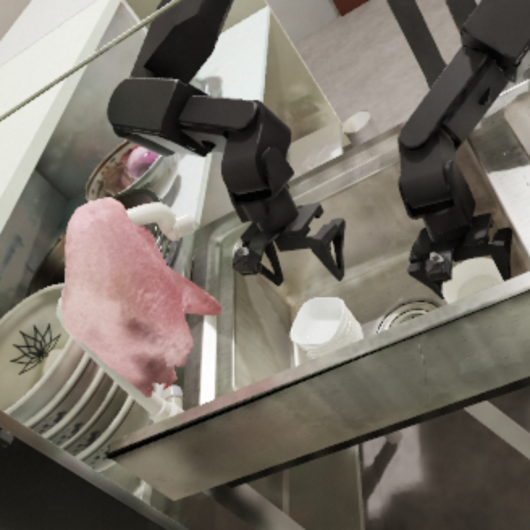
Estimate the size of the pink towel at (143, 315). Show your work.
True span ≈ 18.0 cm
Edges: (66, 238), (187, 359)
Span in the image = sqrt((187 - 66)^2 + (359 - 238)^2) = 171 px
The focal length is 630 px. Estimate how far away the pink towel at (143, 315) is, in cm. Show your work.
Depth = focal length * true span / span in the image = 630 * 18.0 / 171 = 66.3 cm
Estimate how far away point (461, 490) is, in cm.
133.6
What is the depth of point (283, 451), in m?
0.67
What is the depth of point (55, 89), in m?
0.92
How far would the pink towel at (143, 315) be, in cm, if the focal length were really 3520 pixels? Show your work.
Depth = focal length * true span / span in the image = 3520 * 18.0 / 171 = 370.5 cm
